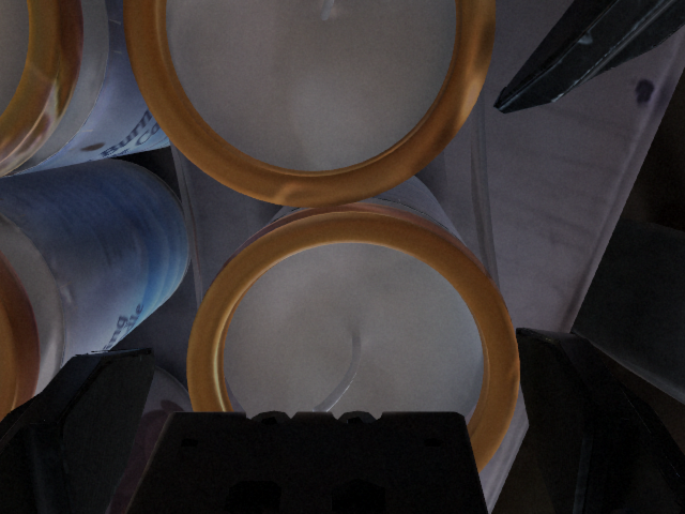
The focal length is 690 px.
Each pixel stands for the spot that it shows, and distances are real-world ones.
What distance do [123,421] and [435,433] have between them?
0.282ft

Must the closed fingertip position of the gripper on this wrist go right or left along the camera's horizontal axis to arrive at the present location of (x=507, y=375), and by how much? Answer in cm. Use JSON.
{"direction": "right", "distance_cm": 3.5}

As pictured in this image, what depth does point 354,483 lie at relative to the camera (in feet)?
0.22

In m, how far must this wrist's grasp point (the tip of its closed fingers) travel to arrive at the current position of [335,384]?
0.01

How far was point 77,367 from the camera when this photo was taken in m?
0.13

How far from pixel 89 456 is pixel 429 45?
106mm

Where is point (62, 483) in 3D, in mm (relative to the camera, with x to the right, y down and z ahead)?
(-46, 37, 114)

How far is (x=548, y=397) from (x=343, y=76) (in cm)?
8.0

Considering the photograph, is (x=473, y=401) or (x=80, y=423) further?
(x=473, y=401)

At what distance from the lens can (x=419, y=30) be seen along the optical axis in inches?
5.82

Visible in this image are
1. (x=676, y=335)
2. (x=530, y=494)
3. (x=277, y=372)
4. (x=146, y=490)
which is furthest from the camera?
(x=530, y=494)

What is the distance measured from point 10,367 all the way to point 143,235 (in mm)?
89

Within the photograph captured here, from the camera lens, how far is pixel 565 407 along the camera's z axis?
4.70 inches

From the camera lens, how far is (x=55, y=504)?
0.12 metres

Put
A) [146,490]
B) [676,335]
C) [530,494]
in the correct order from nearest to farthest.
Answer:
[146,490]
[676,335]
[530,494]

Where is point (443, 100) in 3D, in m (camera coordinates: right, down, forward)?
(0.019, -0.029, 0.128)

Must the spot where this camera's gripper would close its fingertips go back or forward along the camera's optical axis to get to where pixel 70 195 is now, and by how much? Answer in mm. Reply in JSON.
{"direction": "forward", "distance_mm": 37}

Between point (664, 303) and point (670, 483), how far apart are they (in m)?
0.33

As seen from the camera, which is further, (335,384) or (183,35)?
(335,384)

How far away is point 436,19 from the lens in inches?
5.78

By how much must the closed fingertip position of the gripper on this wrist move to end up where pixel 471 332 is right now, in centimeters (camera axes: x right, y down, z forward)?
(3.3, -0.2, 0.1)

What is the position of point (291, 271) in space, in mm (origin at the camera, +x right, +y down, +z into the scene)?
(-12, 3, 164)

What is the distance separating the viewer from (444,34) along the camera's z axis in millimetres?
147

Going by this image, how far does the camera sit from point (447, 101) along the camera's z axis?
5.01 inches

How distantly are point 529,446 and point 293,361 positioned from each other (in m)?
0.81

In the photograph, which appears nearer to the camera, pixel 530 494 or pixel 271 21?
pixel 271 21

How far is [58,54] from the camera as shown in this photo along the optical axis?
0.13 metres
